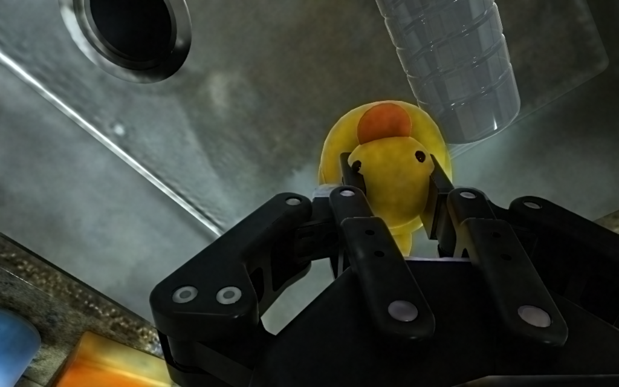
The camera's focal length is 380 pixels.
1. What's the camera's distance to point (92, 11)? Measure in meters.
Roughly 0.314 m from the viewpoint.
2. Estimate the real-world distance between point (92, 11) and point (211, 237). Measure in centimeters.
It comes to 23.4 cm.
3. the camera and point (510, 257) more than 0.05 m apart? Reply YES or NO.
YES
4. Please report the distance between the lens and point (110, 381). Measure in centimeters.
Its depth is about 28.0 cm.
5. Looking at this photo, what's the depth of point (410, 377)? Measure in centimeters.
6.8 cm.
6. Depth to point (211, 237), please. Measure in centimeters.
That's 41.3 cm.
